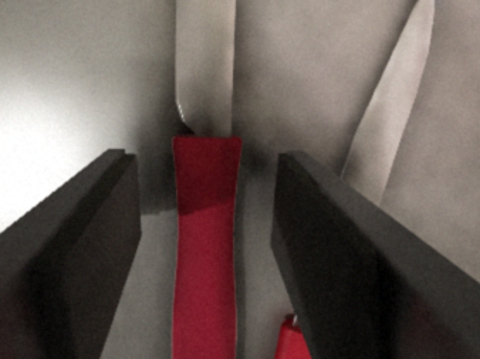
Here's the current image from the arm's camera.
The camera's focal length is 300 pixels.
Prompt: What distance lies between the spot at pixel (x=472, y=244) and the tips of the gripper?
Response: 8.2 cm

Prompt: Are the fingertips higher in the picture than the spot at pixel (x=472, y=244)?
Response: yes

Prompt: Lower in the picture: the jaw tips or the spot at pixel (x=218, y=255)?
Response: the spot at pixel (x=218, y=255)

